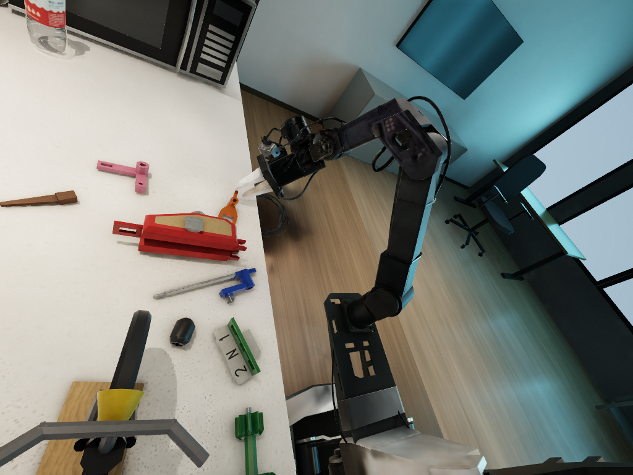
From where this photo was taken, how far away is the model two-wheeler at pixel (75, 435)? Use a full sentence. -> From the lens, the model two-wheeler at pixel (75, 435) is about 17.6 cm away.
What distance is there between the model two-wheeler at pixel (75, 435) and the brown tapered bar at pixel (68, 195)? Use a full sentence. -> A string stretched from the model two-wheeler at pixel (75, 435) to the brown tapered bar at pixel (68, 195) would measure 44.0 cm.
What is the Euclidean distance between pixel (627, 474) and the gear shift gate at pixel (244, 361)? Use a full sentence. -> Measured in 3D, the distance from pixel (627, 474) to the gear shift gate at pixel (244, 361) is 48.1 cm.
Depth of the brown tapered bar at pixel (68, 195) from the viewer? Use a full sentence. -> The brown tapered bar at pixel (68, 195) lies at roughly 47.2 cm from the camera.
